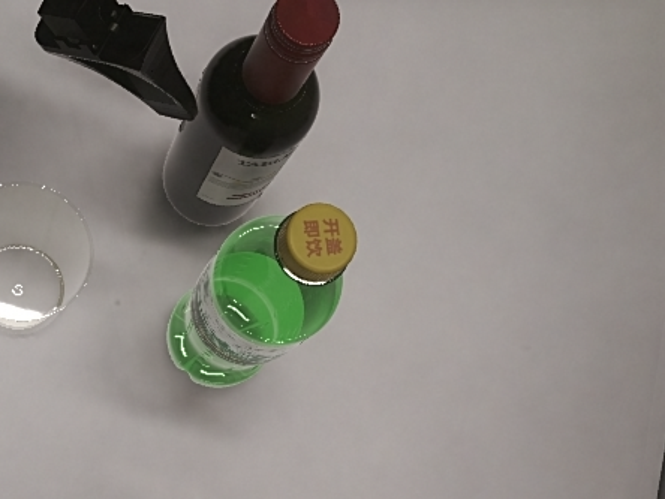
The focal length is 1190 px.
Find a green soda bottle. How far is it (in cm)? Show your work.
Location: (258, 283)
Opposite edges: (226, 238), (298, 344)
Size in pixels = sqrt((298 - 226)^2 + (344 - 238)^2) = 128 px
Real size ≈ 6.0 cm
Distance = focal length * real size / size in pixels = 1190 * 6.0 / 128 = 55.8 cm
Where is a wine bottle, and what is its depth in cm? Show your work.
Location: (205, 183)
Opposite edges: (199, 83), (309, 131)
Size in pixels = sqrt((309 - 199)^2 + (131 - 83)^2) = 120 px
Real size ≈ 6.0 cm
Distance = focal length * real size / size in pixels = 1190 * 6.0 / 120 = 59.5 cm
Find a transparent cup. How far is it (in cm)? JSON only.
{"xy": [45, 239], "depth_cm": 68.8}
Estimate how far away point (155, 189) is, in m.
0.73
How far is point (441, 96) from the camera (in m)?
0.77
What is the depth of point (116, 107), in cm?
73.5
